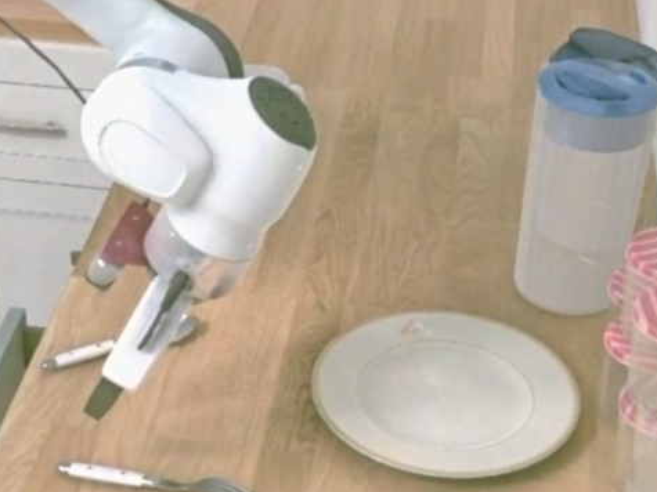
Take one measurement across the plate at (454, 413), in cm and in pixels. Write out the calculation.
True size ≈ 25.8 cm
Edge pixels: (311, 380), (580, 407)
Size in pixels = √((580 − 311)² + (407 − 380)²) = 270 px
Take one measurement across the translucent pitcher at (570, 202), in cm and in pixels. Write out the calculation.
True size ≈ 13.3 cm
Edge pixels: (524, 197), (655, 213)
Size in pixels = √((655 − 524)² + (213 − 197)²) = 132 px
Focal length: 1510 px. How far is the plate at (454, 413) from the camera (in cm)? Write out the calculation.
Distance = focal length × true size ÷ size in pixels = 1510 × 25.8 ÷ 270 = 144.3 cm
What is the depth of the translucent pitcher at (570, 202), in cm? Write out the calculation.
Distance = focal length × true size ÷ size in pixels = 1510 × 13.3 ÷ 132 = 152.1 cm
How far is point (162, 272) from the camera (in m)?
1.24
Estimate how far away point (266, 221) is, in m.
1.21
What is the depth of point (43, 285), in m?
2.43
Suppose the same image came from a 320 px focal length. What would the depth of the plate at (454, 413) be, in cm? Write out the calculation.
Distance = focal length × true size ÷ size in pixels = 320 × 25.8 ÷ 270 = 30.6 cm
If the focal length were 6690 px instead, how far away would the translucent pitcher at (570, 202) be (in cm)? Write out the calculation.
Distance = focal length × true size ÷ size in pixels = 6690 × 13.3 ÷ 132 = 674.1 cm
